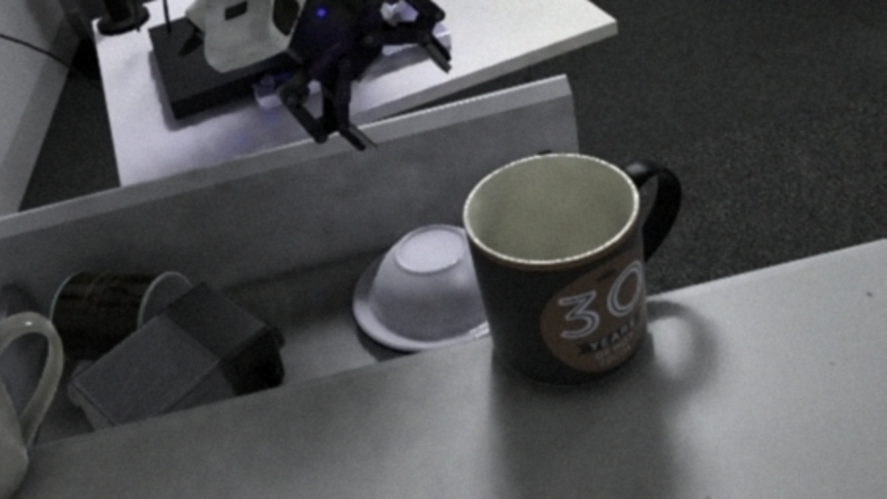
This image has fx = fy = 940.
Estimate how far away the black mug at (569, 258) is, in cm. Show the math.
Physical span: about 12.4 cm
Edges: (564, 387), (574, 154)
Span in pixels = sqrt((574 - 564)^2 + (387 - 154)^2) = 233 px
Depth = focal length * physical span / span in pixels = 940 * 12.4 / 233 = 50.0 cm
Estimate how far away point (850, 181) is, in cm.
188.9
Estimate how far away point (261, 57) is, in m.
0.638
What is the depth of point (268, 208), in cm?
89.4
